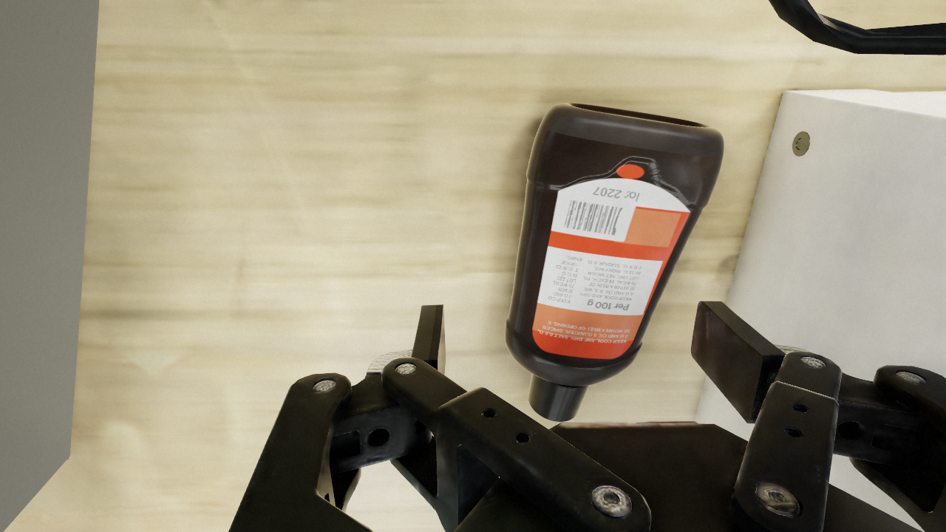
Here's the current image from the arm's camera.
Please tell me how far I should go up or down in the end effector's frame to center on the dark bottle at [644, 196]. Answer in cm. Round it. Answer in JSON. Positive means up.
=> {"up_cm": 4}
Which is nearer the gripper, the spot at pixel [228, 496] or the spot at pixel [224, 304]? Answer in JSON.
=> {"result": "spot at pixel [224, 304]"}
lateral offset of the dark bottle at [644, 196] from the gripper fingers? Answer in cm. Round it. Answer in JSON. Positive means left.
=> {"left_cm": -4}
What distance is the dark bottle at [644, 196] from the camera at? Answer in cm. Round it. Answer in JSON.
=> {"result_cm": 19}
What side-to-side motion aligns the claw with the spot at pixel [265, 261]? Answer in cm. Round it. Answer in JSON. Count left as positive.
=> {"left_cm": 14}
